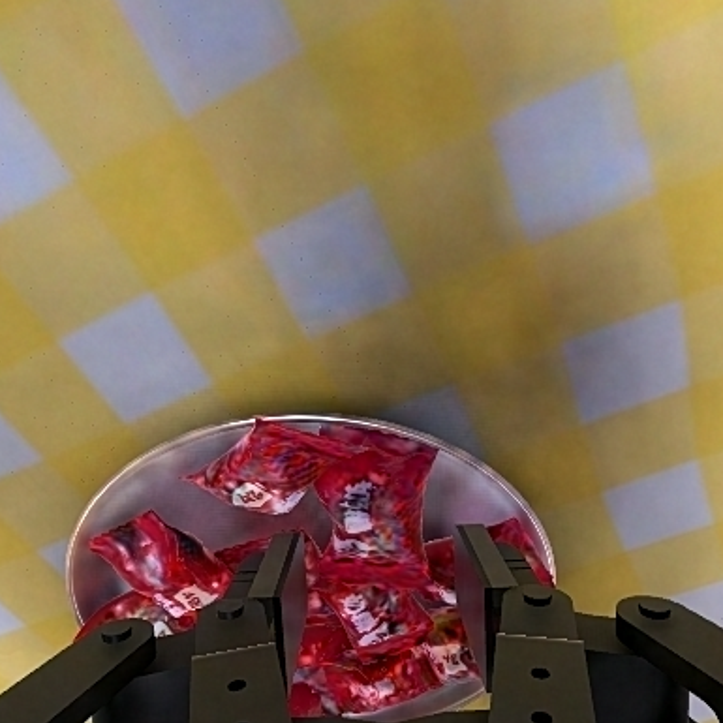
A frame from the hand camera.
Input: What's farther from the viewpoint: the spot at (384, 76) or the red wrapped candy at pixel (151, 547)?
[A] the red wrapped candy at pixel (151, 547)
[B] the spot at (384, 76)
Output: [A]
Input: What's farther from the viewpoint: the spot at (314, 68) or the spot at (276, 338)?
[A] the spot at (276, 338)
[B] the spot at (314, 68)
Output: [A]
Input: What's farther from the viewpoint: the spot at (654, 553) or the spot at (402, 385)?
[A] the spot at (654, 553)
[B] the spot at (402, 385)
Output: [A]
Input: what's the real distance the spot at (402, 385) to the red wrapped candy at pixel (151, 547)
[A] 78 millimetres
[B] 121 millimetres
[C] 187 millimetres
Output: [A]
